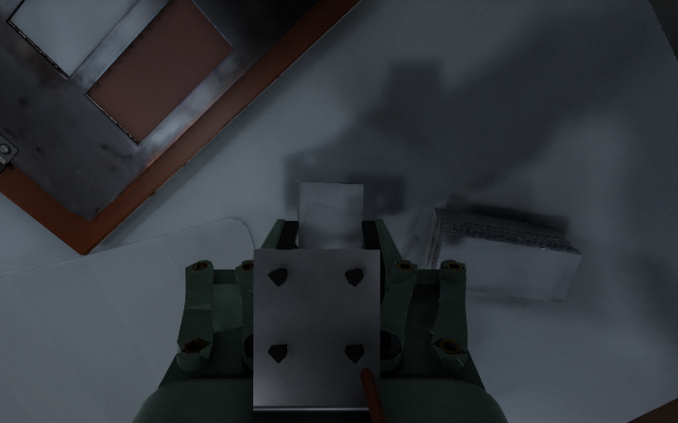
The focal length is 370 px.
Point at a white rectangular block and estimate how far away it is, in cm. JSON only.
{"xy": [498, 258], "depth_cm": 21.4}
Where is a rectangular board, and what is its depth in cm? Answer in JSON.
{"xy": [88, 177], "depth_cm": 21.3}
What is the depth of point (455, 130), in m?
0.223
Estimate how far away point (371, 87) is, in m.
0.212
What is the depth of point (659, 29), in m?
0.204
